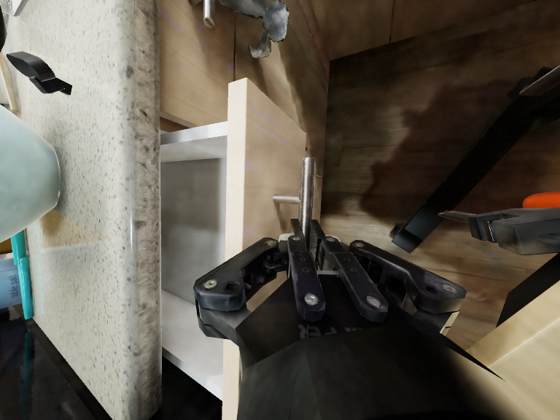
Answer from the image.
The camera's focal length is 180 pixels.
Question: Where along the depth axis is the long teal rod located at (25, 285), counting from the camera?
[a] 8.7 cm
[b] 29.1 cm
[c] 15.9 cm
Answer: b

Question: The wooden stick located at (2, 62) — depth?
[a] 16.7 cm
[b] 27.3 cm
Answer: b

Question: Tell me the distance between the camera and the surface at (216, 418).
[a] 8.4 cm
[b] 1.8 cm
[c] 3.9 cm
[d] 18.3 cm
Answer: d

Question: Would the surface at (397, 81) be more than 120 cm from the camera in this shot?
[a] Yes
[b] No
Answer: b

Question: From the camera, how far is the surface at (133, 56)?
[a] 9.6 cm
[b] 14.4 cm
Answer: b

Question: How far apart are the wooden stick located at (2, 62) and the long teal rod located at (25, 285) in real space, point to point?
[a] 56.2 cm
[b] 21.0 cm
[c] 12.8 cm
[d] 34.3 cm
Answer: d

